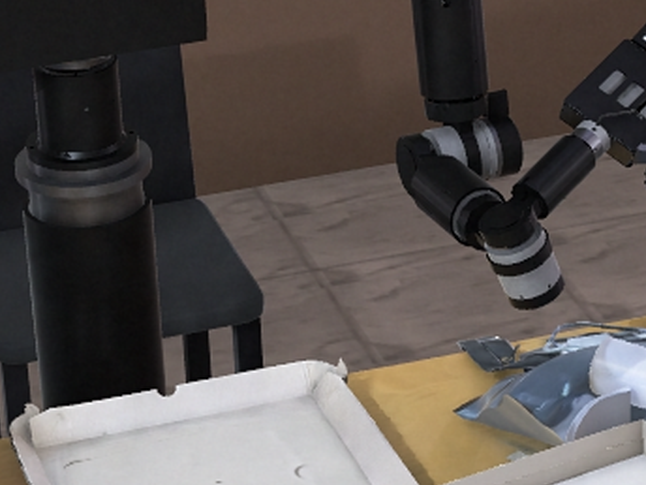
<question>Range to the surface at (x=258, y=446)?</question>
<answer>The camera is separated from the surface at (x=258, y=446) by 3.14 m.</answer>
<question>Distance of the surface at (x=451, y=132) from the lens?</question>
<answer>From the look of it, the surface at (x=451, y=132) is 3.28 m from the camera.</answer>
<question>For this image, determine the depth of the surface at (x=429, y=79).</question>
<answer>The surface at (x=429, y=79) lies at roughly 3.25 m from the camera.</answer>
<question>Under 2 m from the camera, the surface at (x=124, y=128)? Reply YES or NO.</question>
<answer>NO</answer>
<question>please estimate depth for the surface at (x=184, y=423)</question>
<answer>The surface at (x=184, y=423) lies at roughly 3.19 m from the camera.</answer>
<question>Compute the norm of the vector from the surface at (x=258, y=446) to the surface at (x=429, y=79).</question>
<answer>The surface at (x=429, y=79) lies at a distance from the surface at (x=258, y=446) of about 0.47 m.</answer>
